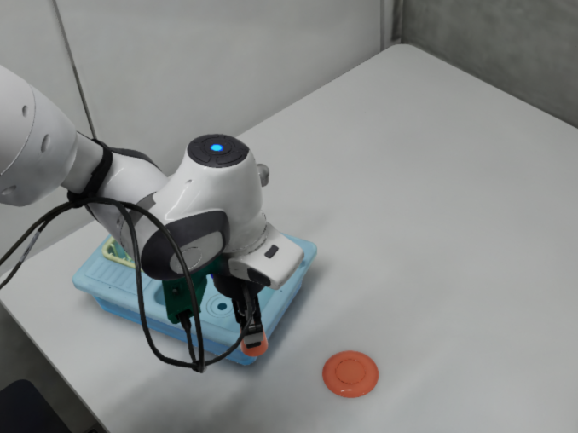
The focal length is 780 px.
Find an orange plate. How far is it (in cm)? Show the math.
Location: (343, 379)
Opposite edges: (322, 374), (378, 374)
Apparent size = 378 - 322 = 56 px
Real size: about 9.7 cm
Distance = focal length * real size / apparent size = 780 * 9.7 / 56 = 135.1 cm
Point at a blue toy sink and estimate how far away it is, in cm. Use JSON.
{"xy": [87, 279], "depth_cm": 143.9}
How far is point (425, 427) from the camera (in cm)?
128.5
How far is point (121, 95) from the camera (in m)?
1.556
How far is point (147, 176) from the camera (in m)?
0.897
